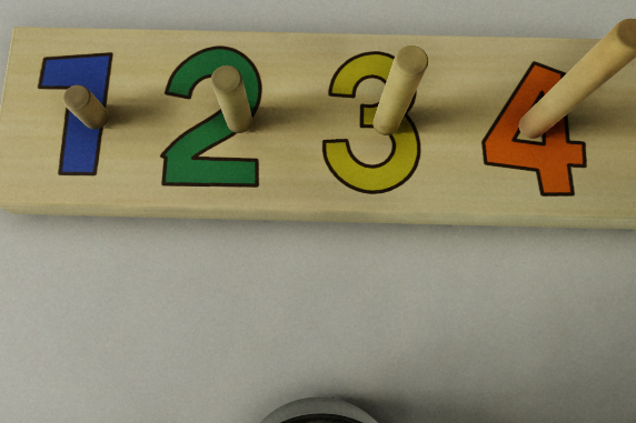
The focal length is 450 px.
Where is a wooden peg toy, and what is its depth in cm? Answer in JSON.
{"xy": [330, 139], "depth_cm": 12.5}
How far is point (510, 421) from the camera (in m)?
0.124
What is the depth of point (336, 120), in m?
0.126
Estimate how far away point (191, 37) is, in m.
0.131
